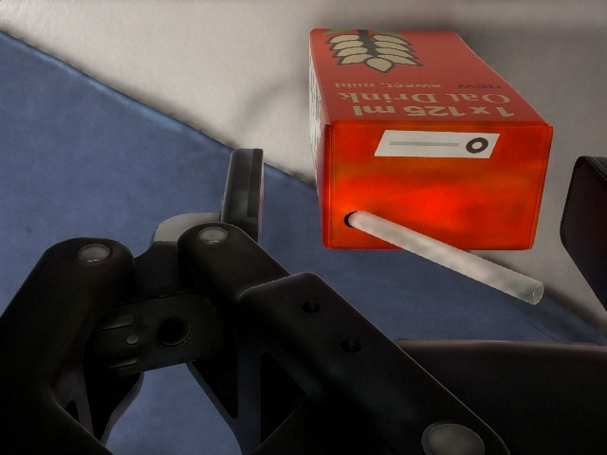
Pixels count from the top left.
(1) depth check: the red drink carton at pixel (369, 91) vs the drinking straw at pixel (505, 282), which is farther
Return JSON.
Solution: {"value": "red drink carton"}
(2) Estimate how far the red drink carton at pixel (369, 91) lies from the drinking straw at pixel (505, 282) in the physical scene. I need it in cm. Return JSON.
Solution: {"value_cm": 6.0}
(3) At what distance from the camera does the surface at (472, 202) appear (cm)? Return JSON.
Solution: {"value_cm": 16.2}
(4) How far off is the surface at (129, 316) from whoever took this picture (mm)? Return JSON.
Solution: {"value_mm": 114}
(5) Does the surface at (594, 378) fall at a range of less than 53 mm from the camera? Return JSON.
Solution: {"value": false}
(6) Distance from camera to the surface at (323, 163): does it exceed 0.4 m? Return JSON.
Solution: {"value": false}
